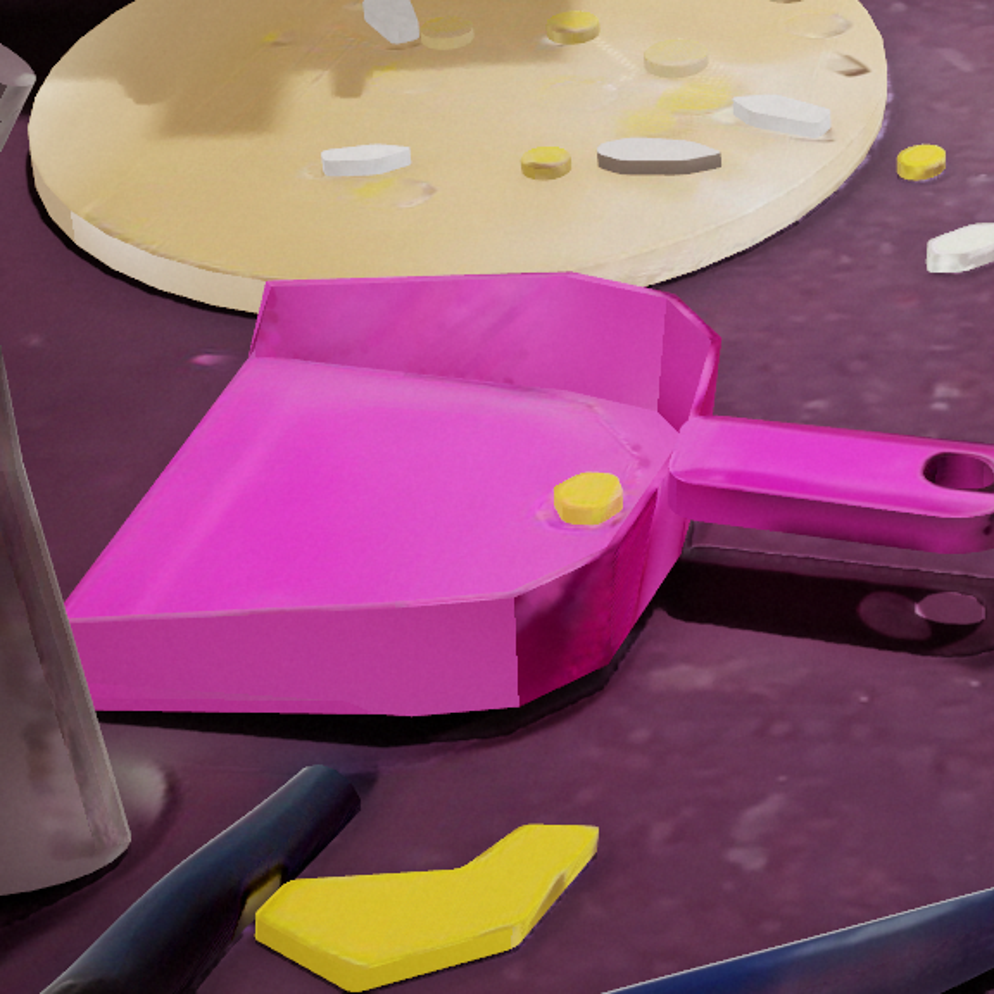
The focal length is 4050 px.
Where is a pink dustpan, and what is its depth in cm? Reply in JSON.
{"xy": [439, 423], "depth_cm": 85.0}
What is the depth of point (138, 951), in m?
0.680
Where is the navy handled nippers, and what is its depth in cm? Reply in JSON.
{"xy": [294, 822], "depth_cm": 72.2}
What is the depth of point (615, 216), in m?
0.912
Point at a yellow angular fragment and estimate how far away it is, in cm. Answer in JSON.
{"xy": [389, 920], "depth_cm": 70.0}
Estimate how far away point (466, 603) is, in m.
0.744
